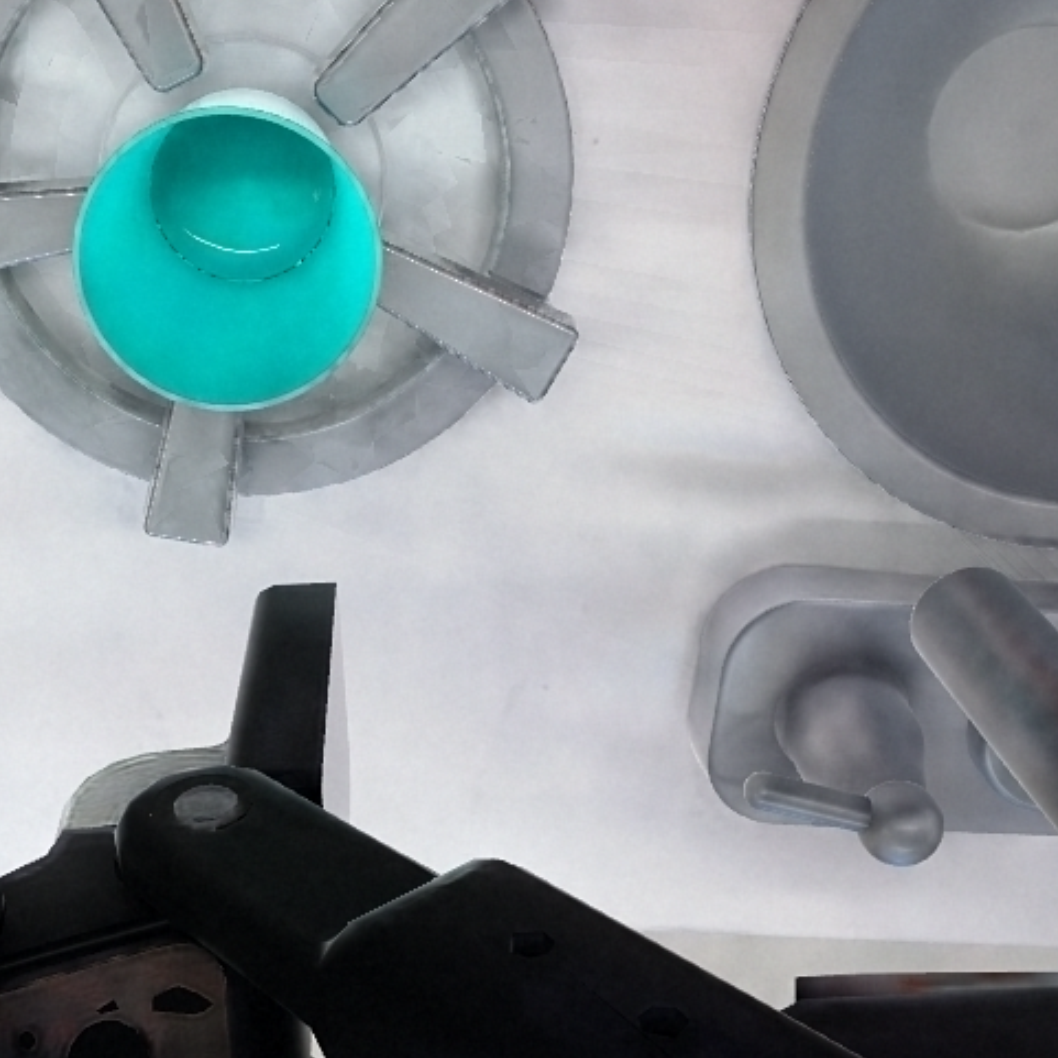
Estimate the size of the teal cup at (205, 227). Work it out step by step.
Actual size: about 4.9 cm
Opposite edges: (141, 130), (312, 386)
Size in the image = sqrt((312 - 141)^2 + (386 - 130)^2) = 308 px
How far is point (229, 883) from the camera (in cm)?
10.1
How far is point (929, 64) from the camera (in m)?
0.40
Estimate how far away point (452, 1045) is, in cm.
8.4
